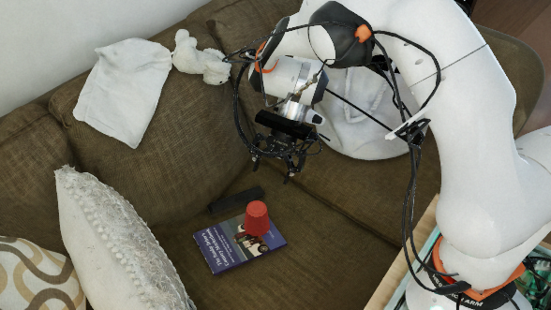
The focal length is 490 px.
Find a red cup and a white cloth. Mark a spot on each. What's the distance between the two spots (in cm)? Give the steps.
Red cup: at (259, 223), depth ≈ 137.0 cm
White cloth: at (118, 73), depth ≈ 130.2 cm
Offset across the image ≈ 55.8 cm
Depth offset = 137.0 − 130.2 = 6.8 cm
Distance = √(offset across the image² + depth offset²) = √(55.8² + 6.8²) = 56.2 cm
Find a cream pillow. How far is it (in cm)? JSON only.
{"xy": [108, 265], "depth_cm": 92.2}
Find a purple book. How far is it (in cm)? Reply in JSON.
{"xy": [237, 245], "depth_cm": 138.5}
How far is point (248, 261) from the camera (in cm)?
136.0
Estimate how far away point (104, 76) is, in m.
1.29
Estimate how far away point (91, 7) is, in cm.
137.7
